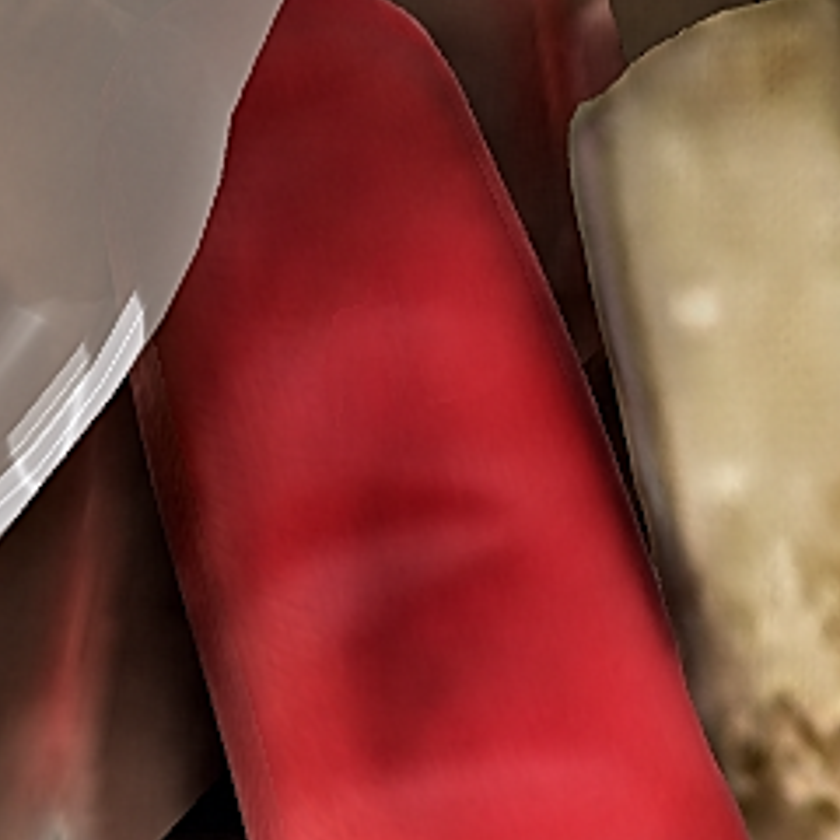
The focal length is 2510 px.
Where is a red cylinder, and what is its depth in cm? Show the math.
Location: (397, 516)
Opposite edges: (203, 666), (636, 524)
Size in the image = sqrt((636 - 203)^2 + (666 - 524)^2) = 456 px
True size: about 4.4 cm
Depth = focal length * true size / size in the image = 2510 * 4.4 / 456 = 24.2 cm
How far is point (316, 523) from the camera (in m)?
0.231
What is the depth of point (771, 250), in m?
0.254
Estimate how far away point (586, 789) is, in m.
0.218
